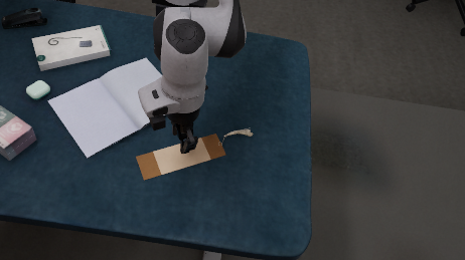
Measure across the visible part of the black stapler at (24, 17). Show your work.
Real span ≈ 10.3 cm
Edge pixels: (1, 20), (39, 16)
Span in the image = √((39 - 1)² + (20 - 16)²) = 38 px
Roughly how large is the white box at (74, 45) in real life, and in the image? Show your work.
Real span ≈ 19.0 cm
Edge pixels: (36, 54), (106, 39)
Span in the image = √((106 - 36)² + (54 - 39)²) = 72 px
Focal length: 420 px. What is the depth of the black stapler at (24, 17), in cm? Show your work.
Depth = focal length · real span / span in the image = 420 · 10.3 / 38 = 113.8 cm
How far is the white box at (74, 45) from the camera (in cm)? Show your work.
Depth = focal length · real span / span in the image = 420 · 19.0 / 72 = 110.8 cm
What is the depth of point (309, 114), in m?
1.147
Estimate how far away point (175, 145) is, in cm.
103.7
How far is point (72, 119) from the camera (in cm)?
104.2
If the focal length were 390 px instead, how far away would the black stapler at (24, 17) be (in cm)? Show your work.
Depth = focal length · real span / span in the image = 390 · 10.3 / 38 = 105.7 cm
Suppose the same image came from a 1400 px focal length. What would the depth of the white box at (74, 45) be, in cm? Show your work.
Depth = focal length · real span / span in the image = 1400 · 19.0 / 72 = 369.4 cm
